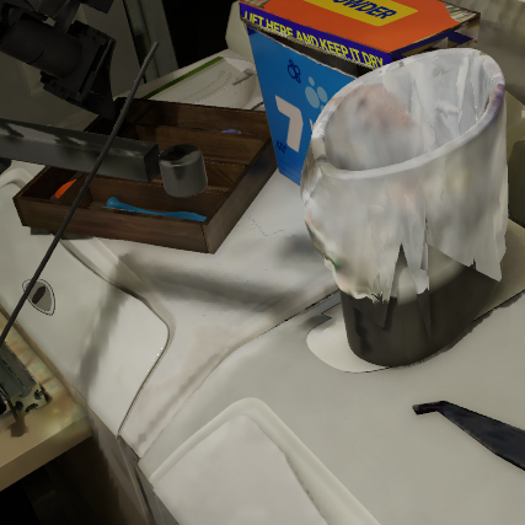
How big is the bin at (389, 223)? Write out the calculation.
True size ≈ 34.8 cm
Edge pixels: (401, 59), (407, 364)
Size in pixels = √((407 − 401)² + (364 − 59)²) = 305 px
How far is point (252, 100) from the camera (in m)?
1.720
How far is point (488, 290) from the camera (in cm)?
123.6
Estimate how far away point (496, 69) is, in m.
1.151
